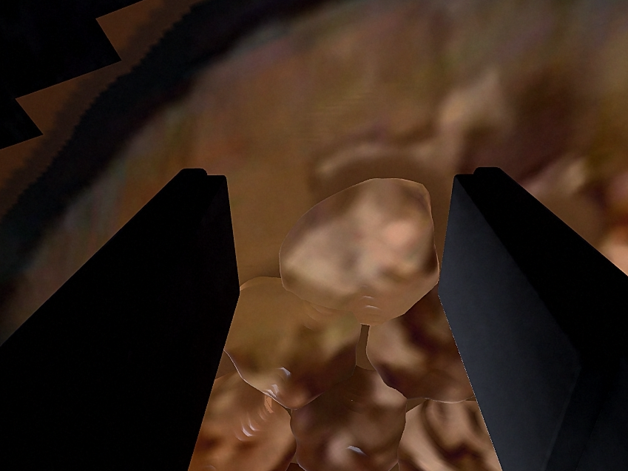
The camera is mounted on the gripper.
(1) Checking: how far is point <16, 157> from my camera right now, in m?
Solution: 0.088
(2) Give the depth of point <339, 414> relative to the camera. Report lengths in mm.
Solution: 102
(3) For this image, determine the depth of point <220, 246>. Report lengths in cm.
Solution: 6.7
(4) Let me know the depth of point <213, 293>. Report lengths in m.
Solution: 0.062
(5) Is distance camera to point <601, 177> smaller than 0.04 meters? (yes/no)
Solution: No
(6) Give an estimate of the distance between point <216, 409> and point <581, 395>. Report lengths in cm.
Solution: 8.1
